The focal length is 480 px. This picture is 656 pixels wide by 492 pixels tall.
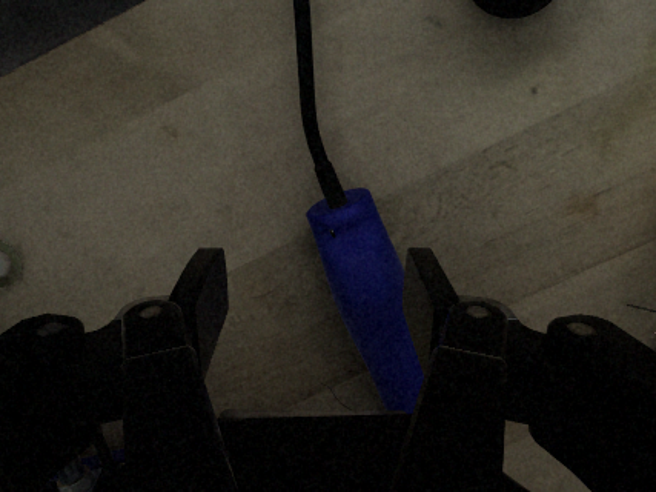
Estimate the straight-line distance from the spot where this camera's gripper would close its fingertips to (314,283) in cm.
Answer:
12.3

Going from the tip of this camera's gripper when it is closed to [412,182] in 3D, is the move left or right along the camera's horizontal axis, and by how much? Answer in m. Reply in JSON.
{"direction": "right", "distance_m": 0.049}

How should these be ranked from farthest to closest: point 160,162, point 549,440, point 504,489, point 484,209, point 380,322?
point 484,209
point 160,162
point 380,322
point 549,440
point 504,489

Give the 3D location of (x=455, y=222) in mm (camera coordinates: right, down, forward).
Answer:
(70, -13, 269)

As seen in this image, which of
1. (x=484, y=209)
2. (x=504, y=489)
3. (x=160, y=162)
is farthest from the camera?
(x=484, y=209)

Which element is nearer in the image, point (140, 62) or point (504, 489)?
point (504, 489)

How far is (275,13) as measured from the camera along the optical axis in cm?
23.1

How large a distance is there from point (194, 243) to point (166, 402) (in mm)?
200

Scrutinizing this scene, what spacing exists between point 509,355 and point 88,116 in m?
0.23

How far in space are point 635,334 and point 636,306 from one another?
22 millimetres

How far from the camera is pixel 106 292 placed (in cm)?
26.3

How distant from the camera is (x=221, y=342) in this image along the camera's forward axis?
0.909ft

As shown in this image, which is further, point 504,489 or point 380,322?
point 380,322

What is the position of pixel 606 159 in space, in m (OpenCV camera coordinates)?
(0.151, -0.047, 0.266)

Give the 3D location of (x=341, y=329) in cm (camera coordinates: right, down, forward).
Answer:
(0.8, 4.9, 28.1)

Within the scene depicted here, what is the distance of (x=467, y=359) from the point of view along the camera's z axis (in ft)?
0.26

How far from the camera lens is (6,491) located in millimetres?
81

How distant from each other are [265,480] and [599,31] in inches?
10.72

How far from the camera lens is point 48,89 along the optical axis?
0.760 ft

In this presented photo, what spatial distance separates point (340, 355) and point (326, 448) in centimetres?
22.0

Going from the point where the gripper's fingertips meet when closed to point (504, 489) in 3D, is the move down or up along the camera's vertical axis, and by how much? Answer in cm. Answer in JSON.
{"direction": "down", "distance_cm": 2.3}

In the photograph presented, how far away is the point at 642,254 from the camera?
0.933ft

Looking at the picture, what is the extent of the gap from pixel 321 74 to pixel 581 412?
0.19 m

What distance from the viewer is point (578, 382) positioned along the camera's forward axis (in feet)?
0.31

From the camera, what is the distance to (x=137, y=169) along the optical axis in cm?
24.6

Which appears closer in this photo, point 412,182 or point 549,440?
point 549,440

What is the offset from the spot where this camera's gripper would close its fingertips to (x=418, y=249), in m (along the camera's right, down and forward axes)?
(0.030, -0.007, -0.010)
